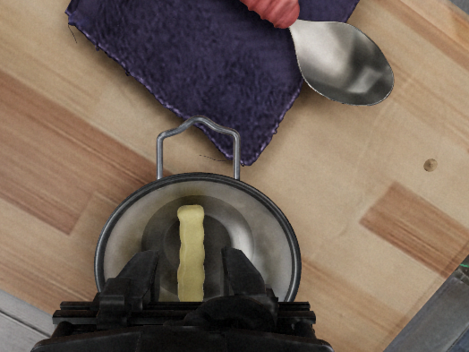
Right now, the spot at pixel (398, 16) is 16cm from the gripper tips.
Relative to the camera, the spot at pixel (25, 87) sits at a depth of 17cm.
In the wrist camera view, aligning the jaws with the spot at pixel (25, 87) takes a move of 8cm to the left and 9cm up.
The lateral shift required before the jaws line up with the spot at pixel (12, 137) is 9cm to the left.
